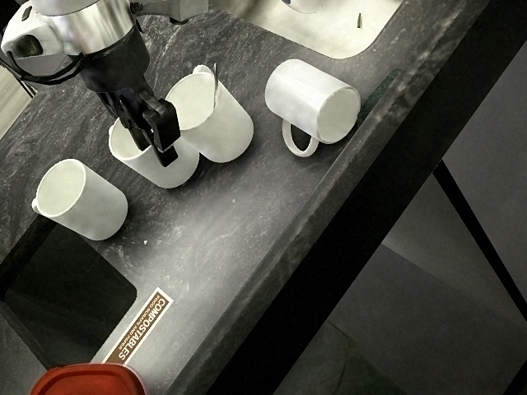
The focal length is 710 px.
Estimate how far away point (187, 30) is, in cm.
100.2
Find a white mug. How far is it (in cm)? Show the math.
Position in the image: (315, 90)
Edge pixels: (292, 59), (334, 142)
Span in pixels = sqrt((334 - 292)^2 + (142 - 59)^2) = 93 px
True span ≈ 10.5 cm
Depth = focal length * true span / span in pixels = 710 * 10.5 / 93 = 80.2 cm
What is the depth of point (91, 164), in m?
0.979
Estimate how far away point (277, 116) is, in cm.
85.9
